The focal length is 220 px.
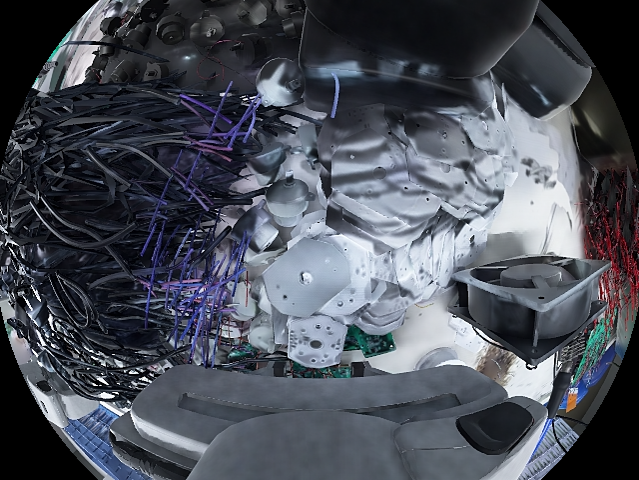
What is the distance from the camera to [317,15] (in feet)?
0.32

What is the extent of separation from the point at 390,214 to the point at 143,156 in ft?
0.48

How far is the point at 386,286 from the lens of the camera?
169mm

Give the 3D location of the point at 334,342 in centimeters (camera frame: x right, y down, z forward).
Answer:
(1.2, 8.3, 16.8)

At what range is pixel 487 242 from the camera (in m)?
0.18

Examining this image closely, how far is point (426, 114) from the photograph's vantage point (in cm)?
13.2

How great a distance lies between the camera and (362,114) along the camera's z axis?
0.466 ft

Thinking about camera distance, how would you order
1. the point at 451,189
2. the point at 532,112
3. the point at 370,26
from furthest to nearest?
the point at 532,112, the point at 451,189, the point at 370,26

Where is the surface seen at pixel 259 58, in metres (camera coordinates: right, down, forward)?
(-0.055, -0.165, 0.153)

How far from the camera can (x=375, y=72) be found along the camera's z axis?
0.359 ft

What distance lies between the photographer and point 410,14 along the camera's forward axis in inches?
2.50

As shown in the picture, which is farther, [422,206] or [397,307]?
[397,307]

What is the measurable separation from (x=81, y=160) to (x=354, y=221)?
19.5 centimetres

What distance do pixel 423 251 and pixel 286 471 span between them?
0.16 m

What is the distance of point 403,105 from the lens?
13.5 centimetres

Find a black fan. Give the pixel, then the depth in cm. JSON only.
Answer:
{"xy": [536, 306], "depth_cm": 7.4}

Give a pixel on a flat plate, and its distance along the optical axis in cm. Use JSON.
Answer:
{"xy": [333, 344], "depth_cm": 16.9}

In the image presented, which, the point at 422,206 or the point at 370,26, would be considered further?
the point at 422,206

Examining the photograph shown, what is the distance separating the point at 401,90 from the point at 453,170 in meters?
0.07
